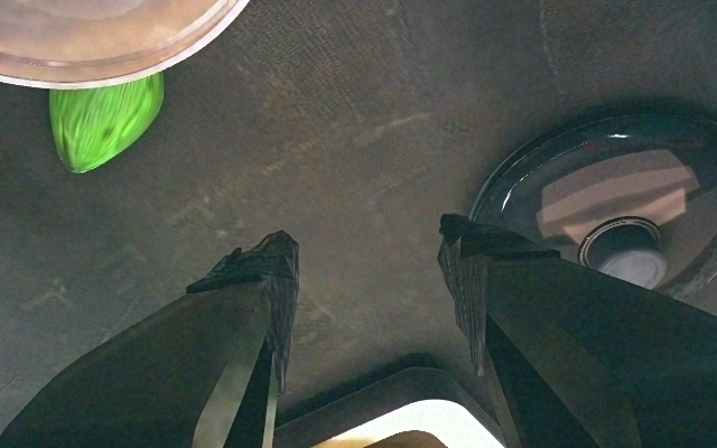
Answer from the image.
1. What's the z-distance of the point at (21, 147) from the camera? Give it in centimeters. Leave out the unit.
27.1
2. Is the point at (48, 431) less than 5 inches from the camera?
yep
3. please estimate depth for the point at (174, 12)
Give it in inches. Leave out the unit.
8.0
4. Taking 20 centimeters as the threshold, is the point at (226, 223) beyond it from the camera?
yep
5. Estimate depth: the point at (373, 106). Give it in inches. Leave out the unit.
10.6
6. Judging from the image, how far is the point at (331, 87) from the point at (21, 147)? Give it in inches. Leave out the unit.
4.4
